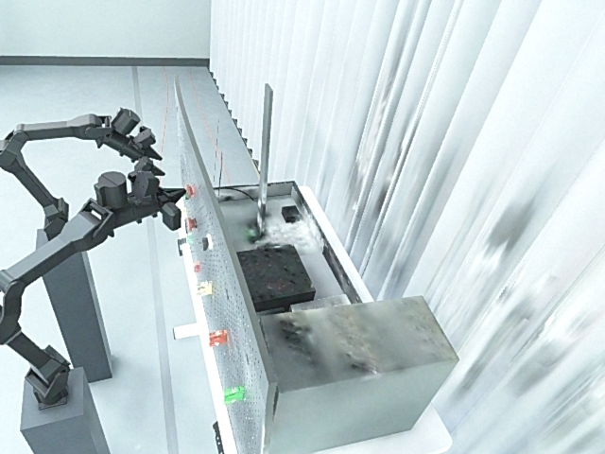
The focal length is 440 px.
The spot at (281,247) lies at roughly one hundred fifty-five centimetres from the camera.
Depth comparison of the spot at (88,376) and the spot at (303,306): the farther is the spot at (88,376).
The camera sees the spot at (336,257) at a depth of one hundred fifty-eight centimetres.
